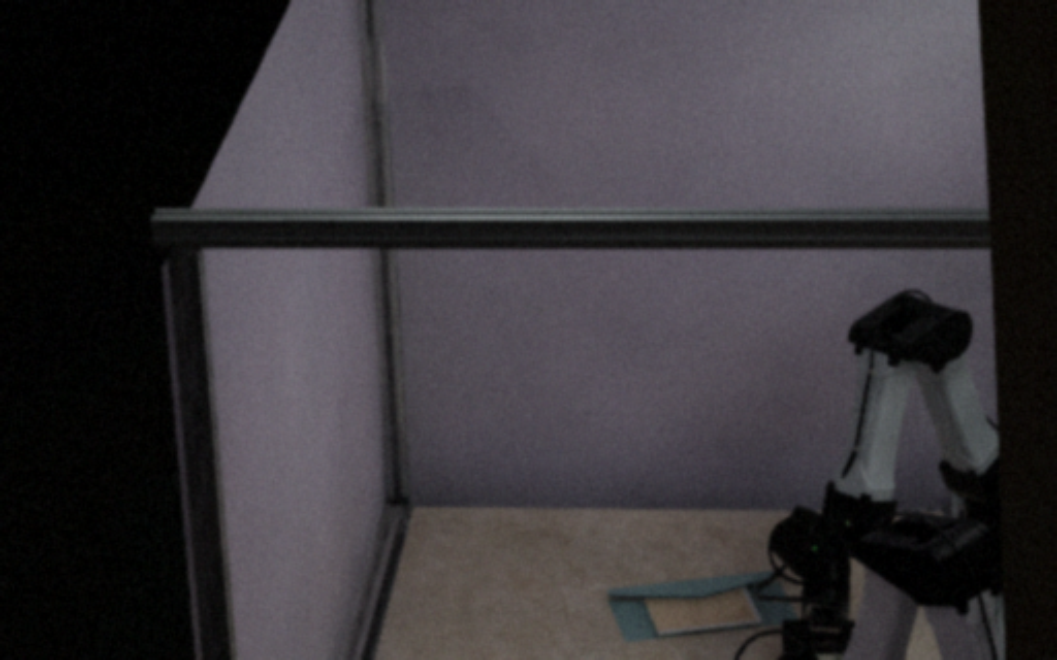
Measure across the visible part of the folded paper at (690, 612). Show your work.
Actual size ≈ 13.0 cm
Edge pixels: (652, 617), (755, 605)
Apparent size = √((755 − 652)² + (617 − 605)²) = 104 px
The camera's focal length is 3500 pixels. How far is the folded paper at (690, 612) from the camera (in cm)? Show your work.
Depth = focal length × actual size / apparent size = 3500 × 13.0 / 104 = 437.5 cm
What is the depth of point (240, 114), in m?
3.64
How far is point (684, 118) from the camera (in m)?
4.49
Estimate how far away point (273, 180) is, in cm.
384.2
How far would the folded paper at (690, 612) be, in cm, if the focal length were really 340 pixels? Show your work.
Depth = focal length × actual size / apparent size = 340 × 13.0 / 104 = 42.5 cm
